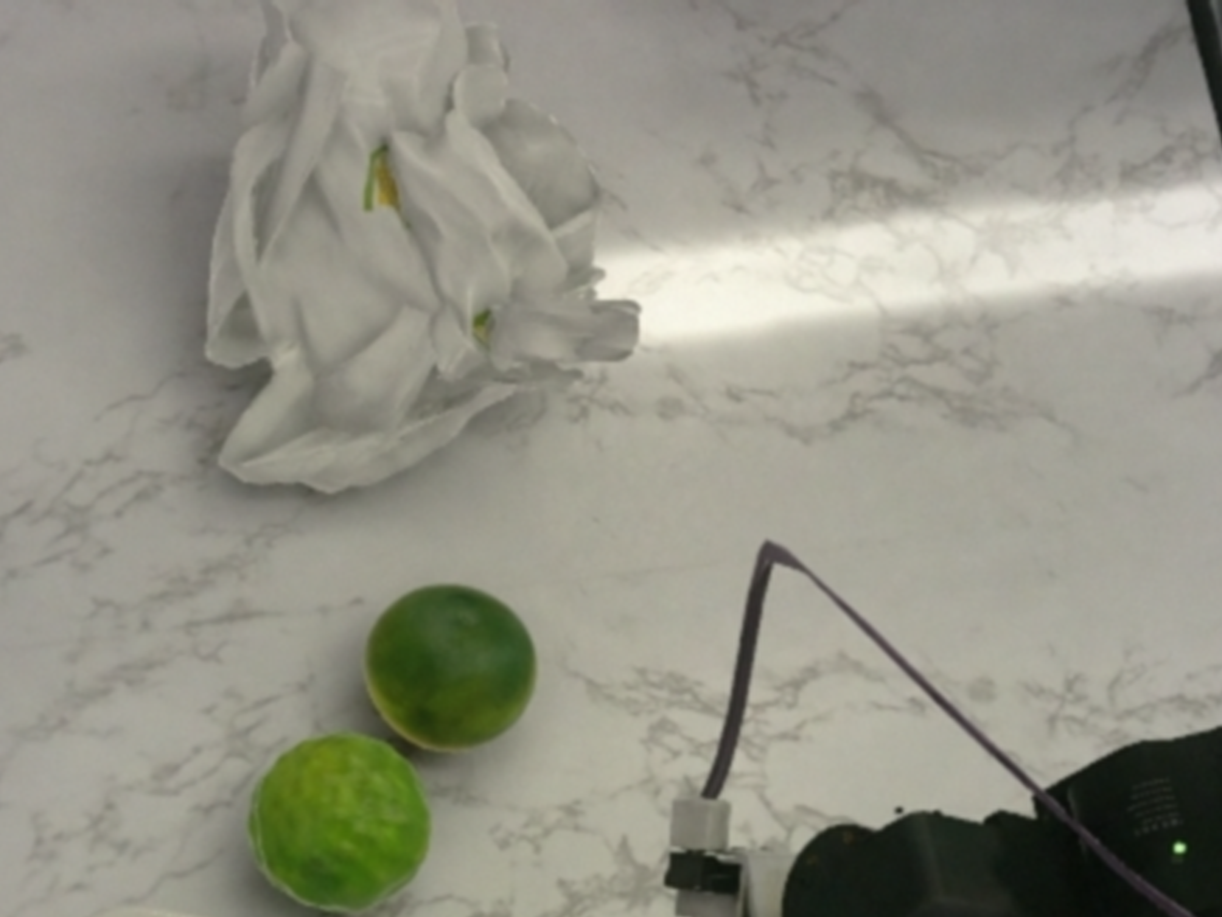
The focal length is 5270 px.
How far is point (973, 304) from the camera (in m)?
2.42
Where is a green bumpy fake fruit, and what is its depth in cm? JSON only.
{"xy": [365, 839], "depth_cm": 220.3}
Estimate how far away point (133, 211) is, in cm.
241.7
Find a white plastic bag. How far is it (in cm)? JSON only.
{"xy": [458, 203], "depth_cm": 227.5}
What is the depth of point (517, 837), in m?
2.28
